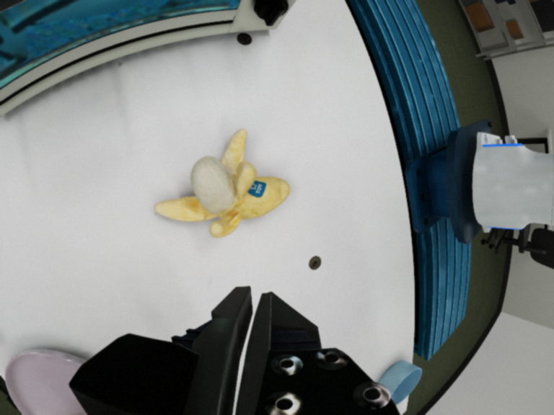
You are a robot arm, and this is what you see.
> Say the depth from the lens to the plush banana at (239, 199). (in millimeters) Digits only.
220
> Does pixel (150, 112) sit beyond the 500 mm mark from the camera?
No
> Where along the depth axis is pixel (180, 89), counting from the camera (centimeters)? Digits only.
22.9
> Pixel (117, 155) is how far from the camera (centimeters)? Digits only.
21.0
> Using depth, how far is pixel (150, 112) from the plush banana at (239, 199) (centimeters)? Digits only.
13.7
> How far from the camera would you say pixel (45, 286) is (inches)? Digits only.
7.1
